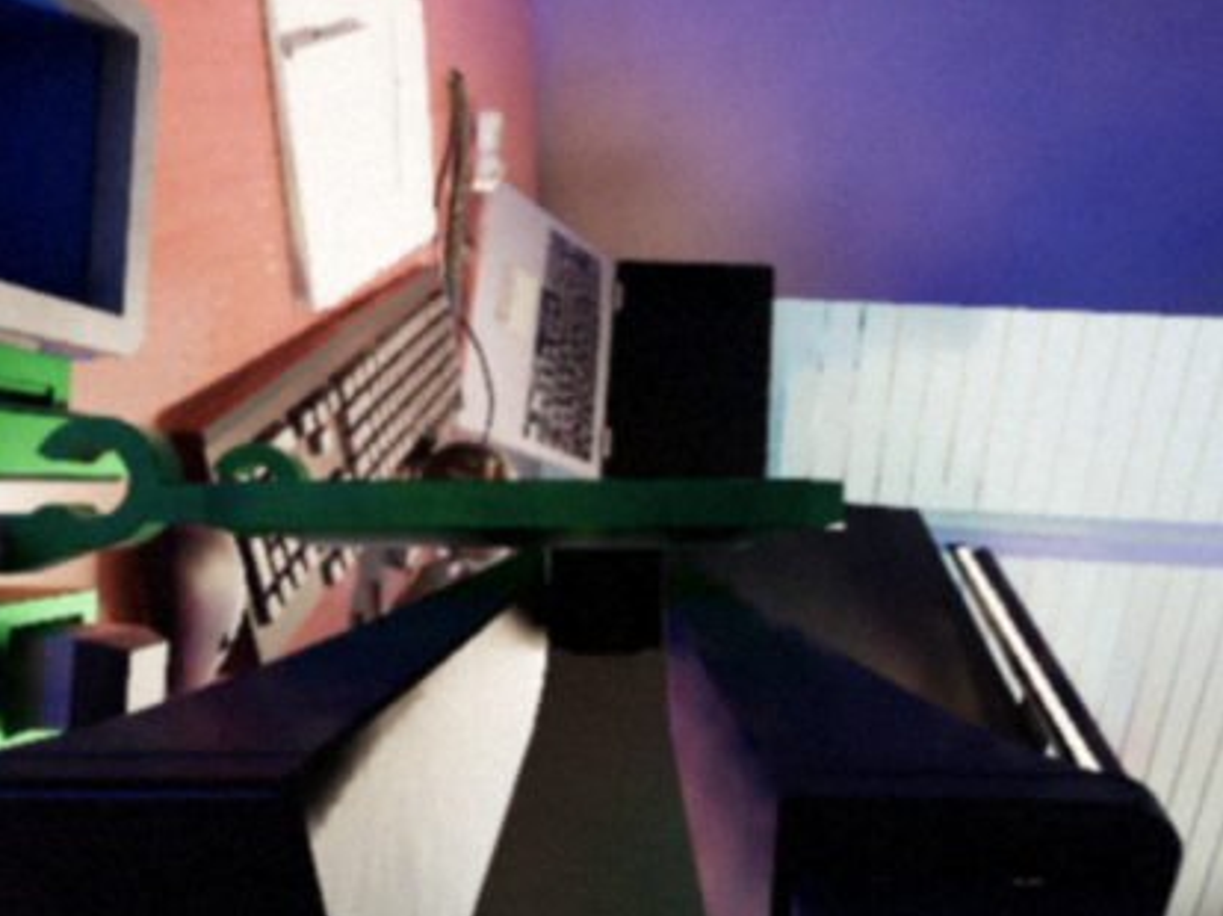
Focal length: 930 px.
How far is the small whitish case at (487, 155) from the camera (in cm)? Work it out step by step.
True span ≈ 8.8 cm
Opposite edges: (487, 110), (487, 192)
Span in the image = 192 - 110 = 82 px
Distance from the camera = focal length × true span / span in the image = 930 × 8.8 / 82 = 99.8 cm
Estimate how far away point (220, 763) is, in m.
0.064
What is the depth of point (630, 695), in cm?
76.6
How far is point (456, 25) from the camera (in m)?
0.951
